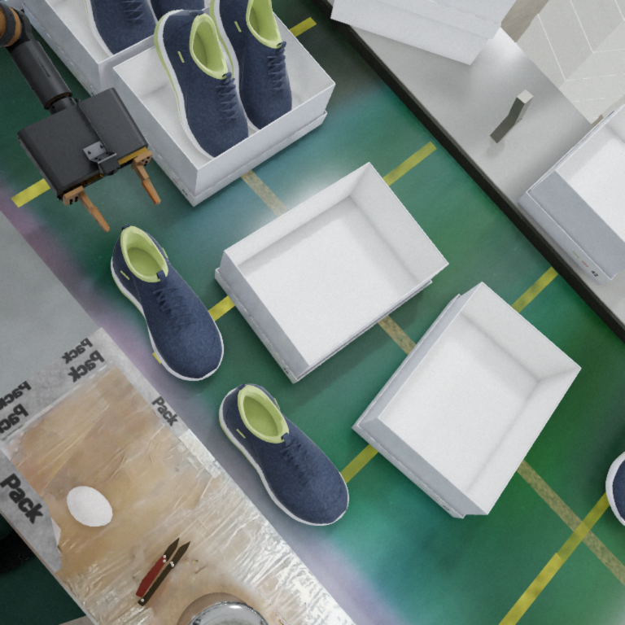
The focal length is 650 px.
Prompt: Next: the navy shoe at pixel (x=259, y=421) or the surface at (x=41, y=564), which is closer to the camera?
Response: navy shoe at pixel (x=259, y=421)

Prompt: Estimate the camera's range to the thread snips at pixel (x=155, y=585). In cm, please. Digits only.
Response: 92.0

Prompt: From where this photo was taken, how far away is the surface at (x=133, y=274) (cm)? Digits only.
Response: 99.0

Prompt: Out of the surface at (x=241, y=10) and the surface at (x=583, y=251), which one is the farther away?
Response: surface at (x=583, y=251)

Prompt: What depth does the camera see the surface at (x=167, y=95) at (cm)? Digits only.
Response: 118.6

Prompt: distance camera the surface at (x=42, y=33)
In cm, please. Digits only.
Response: 115.0

